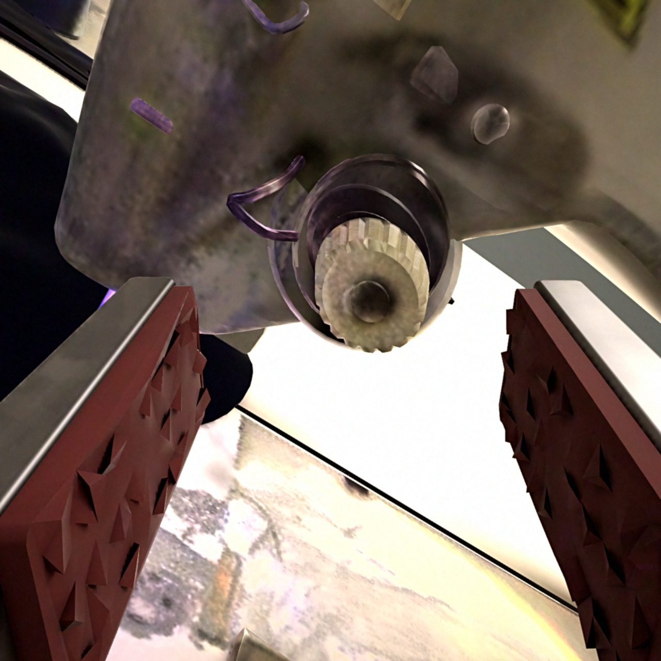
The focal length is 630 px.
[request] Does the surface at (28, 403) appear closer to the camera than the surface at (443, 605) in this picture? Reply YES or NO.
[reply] YES.
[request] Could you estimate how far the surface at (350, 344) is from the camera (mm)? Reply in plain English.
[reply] 87 mm.
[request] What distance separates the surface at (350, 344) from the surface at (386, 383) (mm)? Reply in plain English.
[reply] Somewhere around 318 mm.
